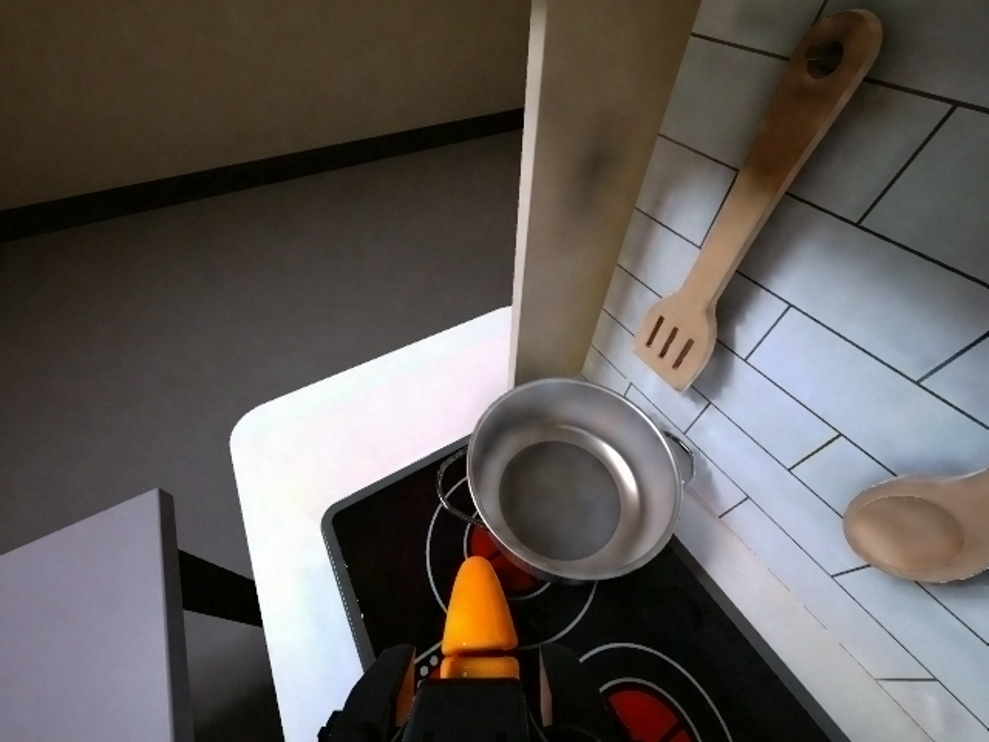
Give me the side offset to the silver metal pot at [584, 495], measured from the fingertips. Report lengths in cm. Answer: right by 6.8 cm
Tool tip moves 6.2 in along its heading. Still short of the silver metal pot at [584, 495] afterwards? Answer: no
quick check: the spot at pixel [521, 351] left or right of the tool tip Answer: right
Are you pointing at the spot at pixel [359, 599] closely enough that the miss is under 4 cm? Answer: no
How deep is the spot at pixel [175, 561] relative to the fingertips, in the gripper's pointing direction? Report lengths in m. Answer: 0.199 m
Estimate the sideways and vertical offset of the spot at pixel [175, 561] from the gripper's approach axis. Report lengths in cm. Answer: left by 29.0 cm and down by 3.2 cm
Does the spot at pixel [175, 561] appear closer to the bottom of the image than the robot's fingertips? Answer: no
